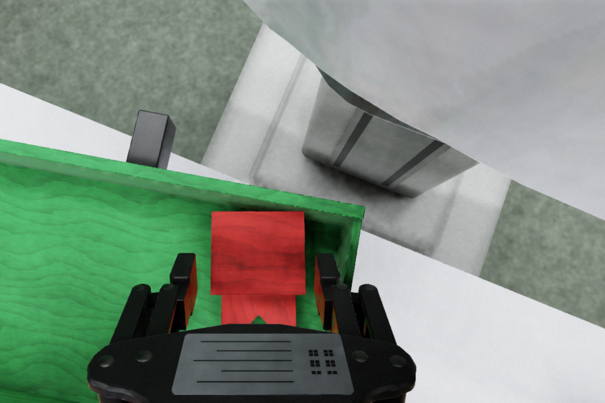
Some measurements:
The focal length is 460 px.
Query: Side offset from my fingertips to the red block (mm)? Use signs: + is right.
Result: -8
Query: how much do i slide the jaws over and up or down so they're lined up on pixel (568, 332)
Use mm. Use signs: + is right and up.
Result: [+268, -153]
Query: In the direction the gripper is pointing, how far off is the red block (mm)?
Result: 25
Query: From the fingertips, how far forward (along the gripper axis) is pixel (40, 140) (mm)?
Result: 254
Query: Operator here: in the gripper camera, should I jog up or down to aim at pixel (268, 279)?
Result: down
